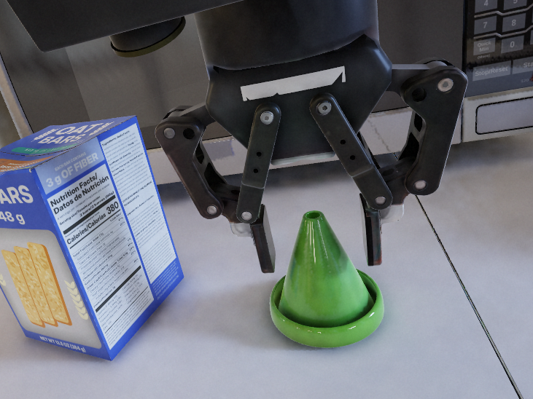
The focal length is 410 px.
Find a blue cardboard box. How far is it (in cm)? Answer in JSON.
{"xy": [81, 215], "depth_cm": 24.3}
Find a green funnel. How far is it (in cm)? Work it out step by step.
Position in the image: (332, 292)
Edges: (273, 322), (352, 262)
Span in the image = √((352 − 273)² + (322 − 262)²) = 99 px
Actual span ≈ 6.1 cm
Distance = focal length × actual span / span in the image = 410 × 6.1 / 99 = 25.3 cm
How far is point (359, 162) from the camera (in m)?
0.189
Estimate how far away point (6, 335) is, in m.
0.320
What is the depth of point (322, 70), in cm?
17.5
